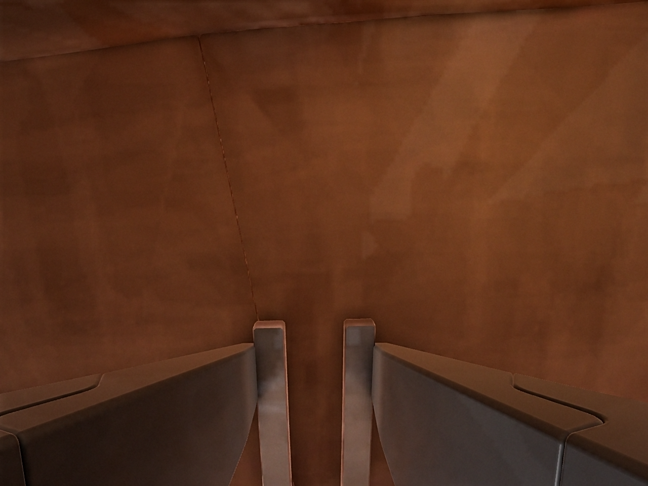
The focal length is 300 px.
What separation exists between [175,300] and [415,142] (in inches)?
3.13

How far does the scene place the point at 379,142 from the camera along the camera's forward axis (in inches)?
3.13

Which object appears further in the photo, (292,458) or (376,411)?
(292,458)

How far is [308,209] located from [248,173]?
0.059 ft

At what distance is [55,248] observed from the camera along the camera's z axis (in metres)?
0.08

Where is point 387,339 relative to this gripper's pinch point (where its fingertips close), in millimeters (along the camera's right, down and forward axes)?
(19, 2, 19)

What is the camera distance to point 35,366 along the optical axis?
0.298 ft

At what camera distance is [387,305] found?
0.09 meters

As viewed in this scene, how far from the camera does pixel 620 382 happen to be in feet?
0.31

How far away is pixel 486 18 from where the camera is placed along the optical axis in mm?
73

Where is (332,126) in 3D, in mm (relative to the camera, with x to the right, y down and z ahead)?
(2, -30, 78)

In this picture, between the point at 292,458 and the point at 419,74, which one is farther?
the point at 292,458

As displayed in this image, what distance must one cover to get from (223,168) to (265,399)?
57 millimetres

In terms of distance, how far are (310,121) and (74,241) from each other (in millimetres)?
72

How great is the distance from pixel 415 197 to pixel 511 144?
2.8 centimetres

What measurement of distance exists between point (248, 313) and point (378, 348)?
41 millimetres

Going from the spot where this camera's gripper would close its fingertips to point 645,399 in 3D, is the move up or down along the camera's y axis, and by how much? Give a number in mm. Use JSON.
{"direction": "down", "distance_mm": 22}

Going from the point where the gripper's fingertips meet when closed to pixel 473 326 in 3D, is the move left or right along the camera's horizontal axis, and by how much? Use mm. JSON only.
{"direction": "right", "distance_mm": 45}

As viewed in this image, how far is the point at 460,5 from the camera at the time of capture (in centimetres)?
7.0

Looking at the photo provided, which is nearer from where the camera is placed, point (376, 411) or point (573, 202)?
point (376, 411)

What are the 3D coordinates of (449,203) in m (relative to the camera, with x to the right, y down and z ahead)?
(0.034, -0.011, 0.083)

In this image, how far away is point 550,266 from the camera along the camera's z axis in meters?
0.09

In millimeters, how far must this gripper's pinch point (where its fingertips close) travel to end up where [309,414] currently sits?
34

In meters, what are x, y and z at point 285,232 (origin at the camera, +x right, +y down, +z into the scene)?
(-0.011, -0.003, 0.083)

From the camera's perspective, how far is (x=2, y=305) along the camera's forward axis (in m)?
0.09
